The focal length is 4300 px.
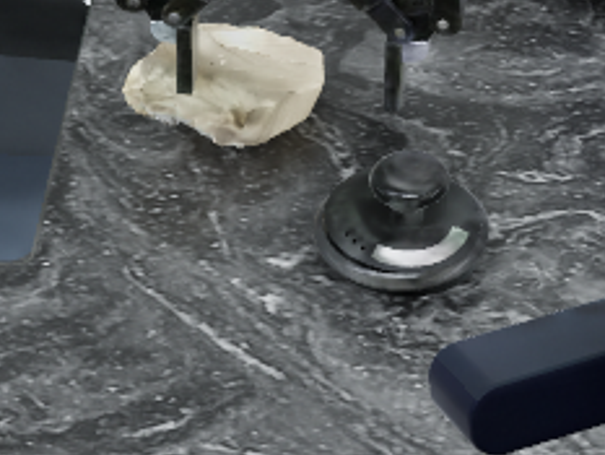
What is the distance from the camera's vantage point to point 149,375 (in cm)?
189.4

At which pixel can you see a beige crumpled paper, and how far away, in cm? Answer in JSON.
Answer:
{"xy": [284, 71], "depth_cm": 202.9}

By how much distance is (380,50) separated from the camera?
2.099 m

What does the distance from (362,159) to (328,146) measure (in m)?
0.019

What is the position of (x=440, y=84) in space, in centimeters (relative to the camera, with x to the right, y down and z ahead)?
(6.6, -6.9, 207.8)

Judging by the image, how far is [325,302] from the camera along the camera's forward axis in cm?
194.0

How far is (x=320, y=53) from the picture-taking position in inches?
80.88

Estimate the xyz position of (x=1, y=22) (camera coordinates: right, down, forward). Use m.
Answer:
(-0.151, -0.103, 2.159)

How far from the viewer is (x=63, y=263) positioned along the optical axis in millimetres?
1956

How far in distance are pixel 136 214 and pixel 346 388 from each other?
0.509 ft

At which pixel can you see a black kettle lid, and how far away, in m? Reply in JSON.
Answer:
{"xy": [388, 219], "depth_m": 1.958}

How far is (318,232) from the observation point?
195.8cm

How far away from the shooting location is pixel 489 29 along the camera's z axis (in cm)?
211.6

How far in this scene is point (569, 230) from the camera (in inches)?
78.33

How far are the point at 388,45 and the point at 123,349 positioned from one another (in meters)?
0.180

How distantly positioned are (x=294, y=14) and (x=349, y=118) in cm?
9.0
